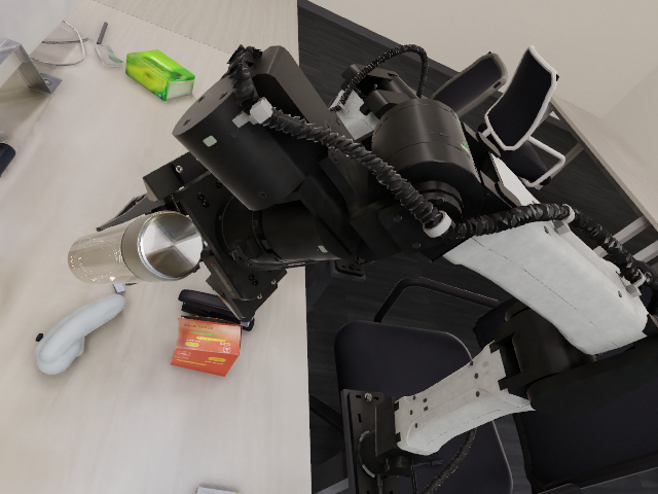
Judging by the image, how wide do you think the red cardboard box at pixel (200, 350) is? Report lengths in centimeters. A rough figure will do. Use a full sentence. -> From the image, the width of the red cardboard box at pixel (200, 350) is estimated at 9cm.
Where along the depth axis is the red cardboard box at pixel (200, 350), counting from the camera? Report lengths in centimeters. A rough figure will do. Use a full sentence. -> The red cardboard box at pixel (200, 350) has a depth from the camera of 55cm.
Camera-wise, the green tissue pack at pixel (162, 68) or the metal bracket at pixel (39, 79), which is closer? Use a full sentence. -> Of the green tissue pack at pixel (162, 68) and the metal bracket at pixel (39, 79), the lower depth value goes to the metal bracket.
